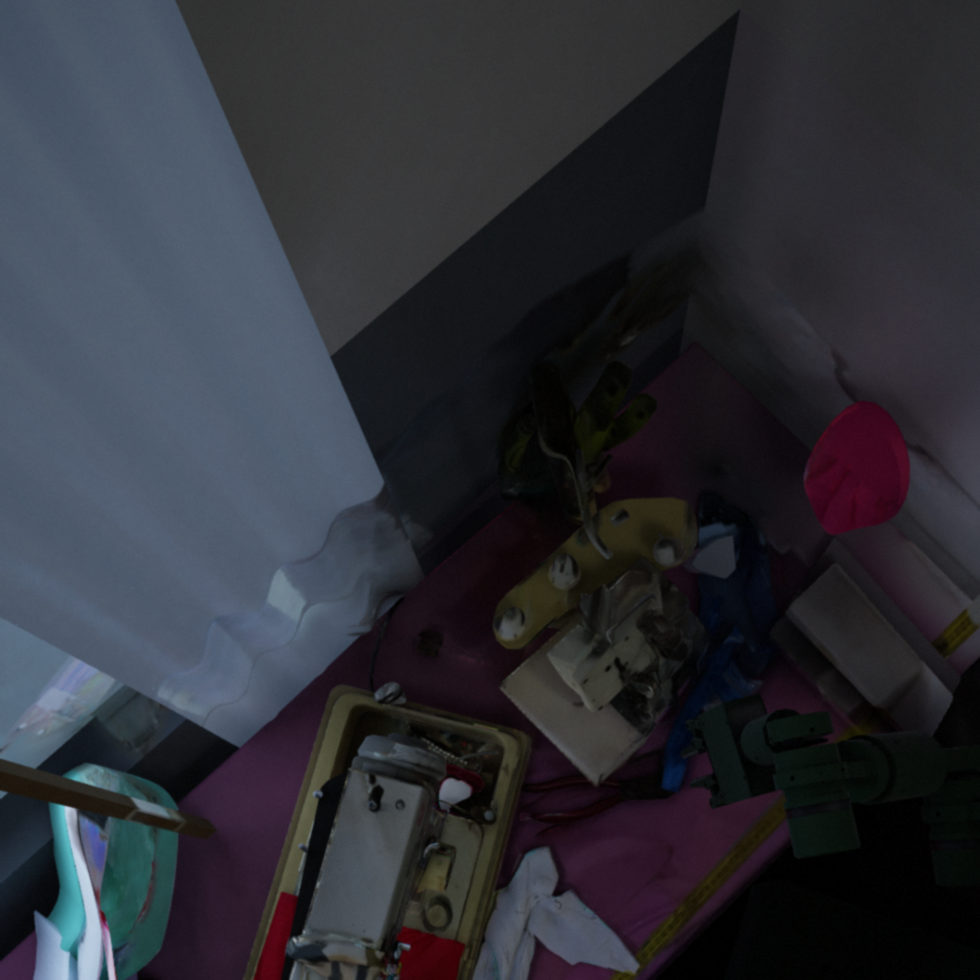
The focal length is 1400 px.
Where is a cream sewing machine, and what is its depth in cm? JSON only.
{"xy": [383, 758], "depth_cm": 137.1}
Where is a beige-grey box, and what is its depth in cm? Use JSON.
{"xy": [857, 663], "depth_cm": 157.7}
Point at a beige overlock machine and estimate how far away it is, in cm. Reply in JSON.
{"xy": [601, 677], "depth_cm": 147.1}
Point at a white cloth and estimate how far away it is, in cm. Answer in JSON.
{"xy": [575, 931], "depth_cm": 156.5}
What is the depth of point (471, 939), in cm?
150.2
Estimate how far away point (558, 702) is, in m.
1.57
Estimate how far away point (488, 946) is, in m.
1.55
